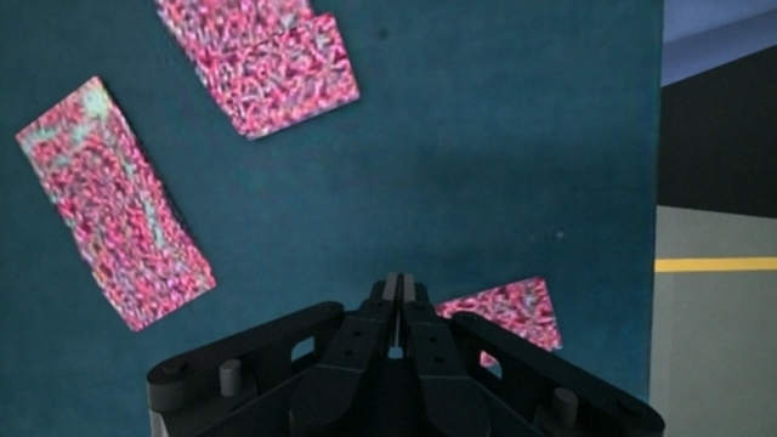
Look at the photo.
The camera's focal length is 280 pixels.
shift to point the jaws at the spot at (96, 124): 22.9cm to the left, 10.2cm up
left/right shift for the pink card at (318, 78): 5.7cm to the left
TCP lateral offset to the pink speckled rectangle at (156, 268): 19.6cm to the left
distance camera to the pink speckled rectangle at (156, 268): 22.0cm
the spot at (659, 168) horizontal side vs hand: right
jaw alignment to the spot at (298, 68): 7.1cm to the left, 13.6cm up
